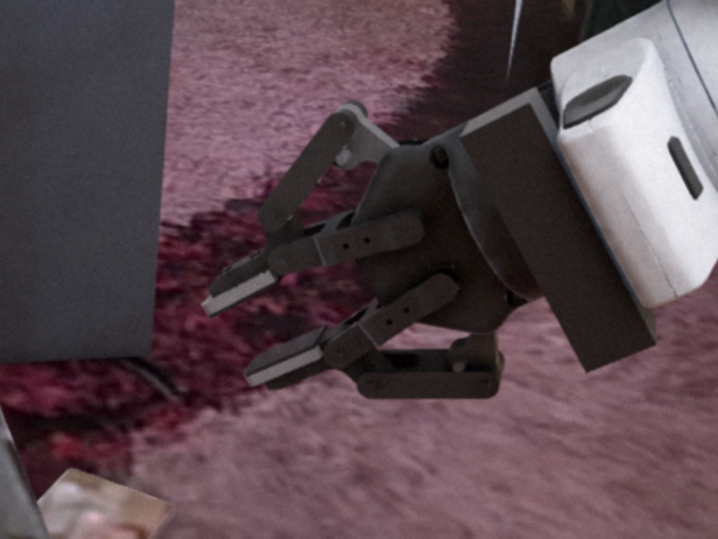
<question>Which is the closer of the two, the spot at pixel column 678, row 31 or the spot at pixel column 676, row 465?</question>
<answer>The spot at pixel column 678, row 31</answer>
<question>Which is the closer of the two, the spot at pixel column 62, row 491 or the spot at pixel column 342, row 175?</question>
<answer>The spot at pixel column 62, row 491</answer>
<question>Which is the closer of the two, the spot at pixel column 344, row 190 or the spot at pixel column 365, row 505?</question>
<answer>The spot at pixel column 365, row 505</answer>
<question>Depth to the spot at pixel column 632, row 421, please. Use centimeters.</question>
<answer>Approx. 98.2 cm</answer>
